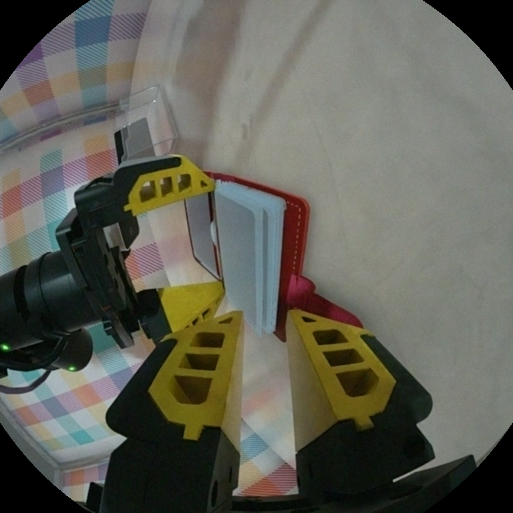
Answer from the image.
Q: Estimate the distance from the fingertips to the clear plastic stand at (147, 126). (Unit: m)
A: The clear plastic stand at (147, 126) is 0.226m away.
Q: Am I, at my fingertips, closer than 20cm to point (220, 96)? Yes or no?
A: yes
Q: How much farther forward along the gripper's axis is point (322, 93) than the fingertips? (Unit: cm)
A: Around 1.9cm forward.
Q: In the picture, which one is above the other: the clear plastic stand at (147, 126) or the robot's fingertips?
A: The clear plastic stand at (147, 126) appears above the robot's fingertips in the picture.
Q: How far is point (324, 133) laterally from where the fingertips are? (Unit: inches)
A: 0.9in right, approximately.
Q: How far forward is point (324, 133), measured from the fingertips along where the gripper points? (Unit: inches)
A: Still 0.7in.
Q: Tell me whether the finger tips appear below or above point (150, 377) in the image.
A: In the image, the finger tips are above point (150, 377).
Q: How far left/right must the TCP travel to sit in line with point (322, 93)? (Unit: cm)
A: 2.1cm right, roughly.
